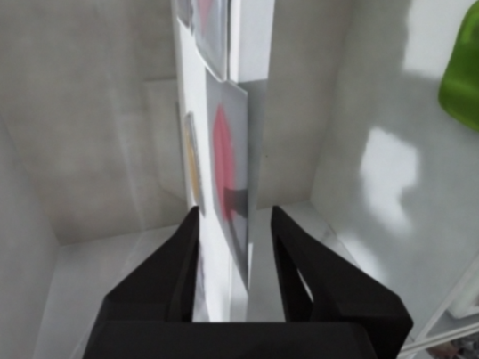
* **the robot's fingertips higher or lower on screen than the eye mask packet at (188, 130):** lower
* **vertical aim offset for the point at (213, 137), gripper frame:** up: 2.4cm
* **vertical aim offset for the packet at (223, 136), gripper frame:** up: 3.7cm
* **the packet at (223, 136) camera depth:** 15.4cm
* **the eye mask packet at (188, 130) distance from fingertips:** 17.5cm
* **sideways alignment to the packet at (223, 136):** left: 0.7cm
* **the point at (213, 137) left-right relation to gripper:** left
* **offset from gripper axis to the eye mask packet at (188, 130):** left: 4.1cm; down: 3.5cm
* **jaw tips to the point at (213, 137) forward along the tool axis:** 4.2cm
